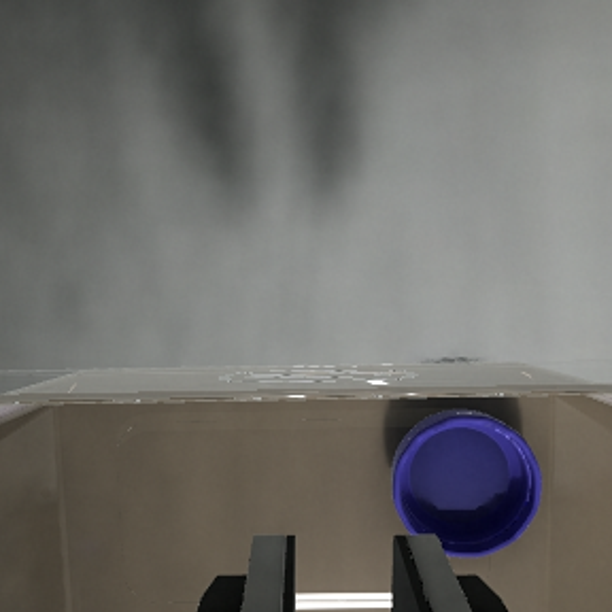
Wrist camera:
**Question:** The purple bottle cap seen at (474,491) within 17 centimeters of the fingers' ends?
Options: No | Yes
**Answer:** Yes

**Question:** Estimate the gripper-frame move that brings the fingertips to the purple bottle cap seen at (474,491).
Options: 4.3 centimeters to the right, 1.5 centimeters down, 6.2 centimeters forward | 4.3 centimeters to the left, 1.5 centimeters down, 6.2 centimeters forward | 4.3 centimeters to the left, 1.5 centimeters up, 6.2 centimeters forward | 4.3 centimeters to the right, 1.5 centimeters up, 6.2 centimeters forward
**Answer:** 4.3 centimeters to the right, 1.5 centimeters down, 6.2 centimeters forward

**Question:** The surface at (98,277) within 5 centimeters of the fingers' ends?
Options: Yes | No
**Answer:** No

